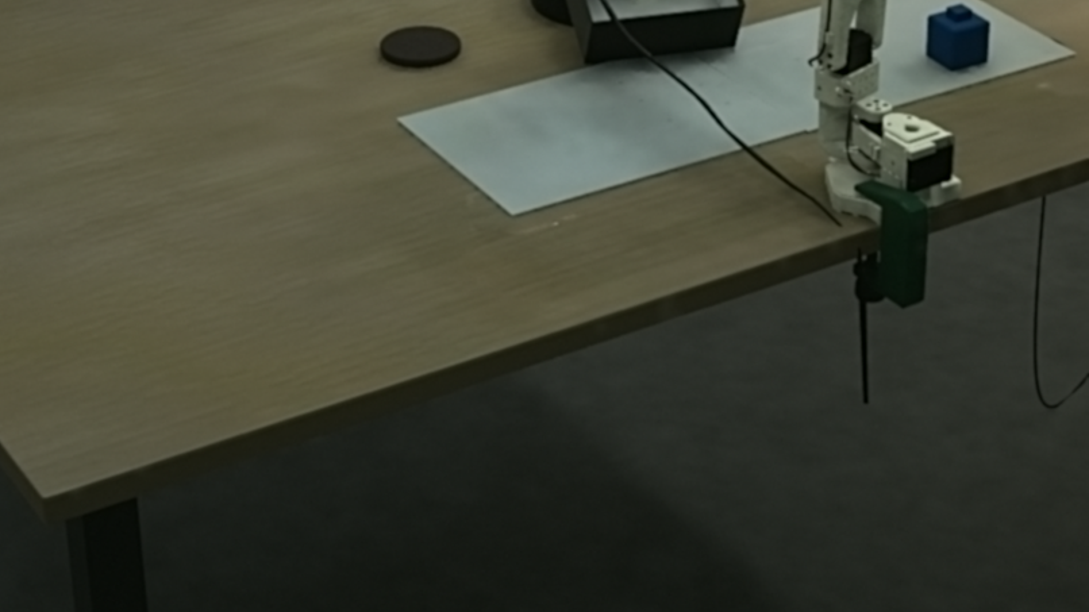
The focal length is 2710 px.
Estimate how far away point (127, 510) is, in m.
2.032
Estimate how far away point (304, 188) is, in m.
2.326
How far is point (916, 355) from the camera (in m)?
3.449
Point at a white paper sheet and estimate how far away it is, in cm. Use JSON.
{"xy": [551, 138], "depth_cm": 238.7}
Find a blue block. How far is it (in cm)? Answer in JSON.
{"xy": [955, 24], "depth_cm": 246.5}
